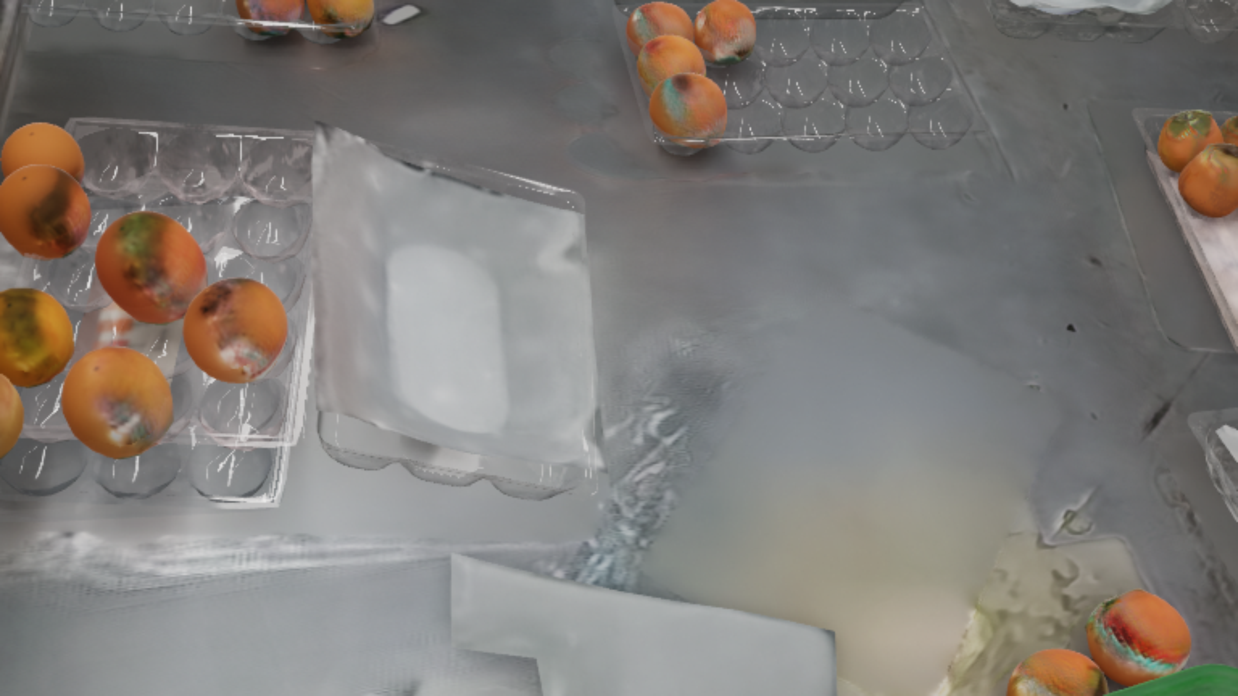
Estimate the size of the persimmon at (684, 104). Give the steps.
Physical size ≈ 4.8 cm
Edge pixels: (650, 104), (724, 104)
Apparent size = 724 - 650 = 74 px
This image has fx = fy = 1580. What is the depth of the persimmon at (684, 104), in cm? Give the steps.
Distance from the camera = focal length · physical size / apparent size = 1580 · 4.8 / 74 = 102.5 cm
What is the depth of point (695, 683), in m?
0.76
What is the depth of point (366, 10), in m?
1.05
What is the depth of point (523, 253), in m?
0.93
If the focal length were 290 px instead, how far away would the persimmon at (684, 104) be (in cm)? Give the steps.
Distance from the camera = focal length · physical size / apparent size = 290 · 4.8 / 74 = 18.8 cm
